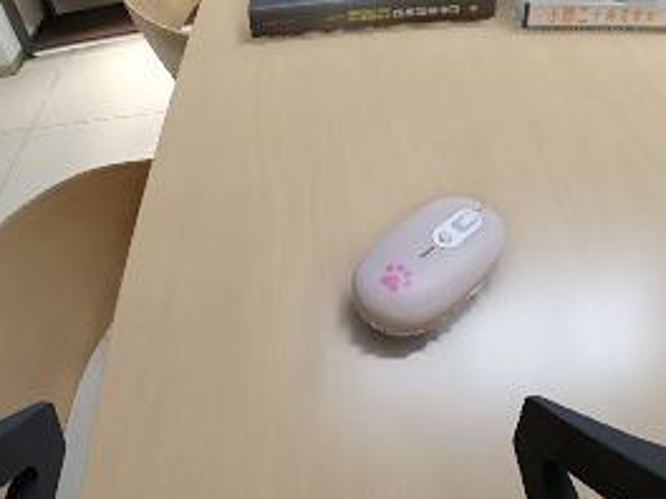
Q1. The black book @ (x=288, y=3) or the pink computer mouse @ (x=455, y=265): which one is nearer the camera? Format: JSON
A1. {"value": "pink computer mouse"}

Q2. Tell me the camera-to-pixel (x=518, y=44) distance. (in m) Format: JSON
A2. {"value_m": 0.446}

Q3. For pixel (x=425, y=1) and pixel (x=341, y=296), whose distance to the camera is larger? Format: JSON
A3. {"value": "pixel (x=425, y=1)"}

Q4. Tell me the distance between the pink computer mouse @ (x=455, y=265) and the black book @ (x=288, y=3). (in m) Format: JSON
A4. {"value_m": 0.313}

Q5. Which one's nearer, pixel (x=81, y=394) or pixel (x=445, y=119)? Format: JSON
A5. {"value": "pixel (x=445, y=119)"}

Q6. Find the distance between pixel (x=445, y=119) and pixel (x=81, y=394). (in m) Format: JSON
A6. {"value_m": 1.018}

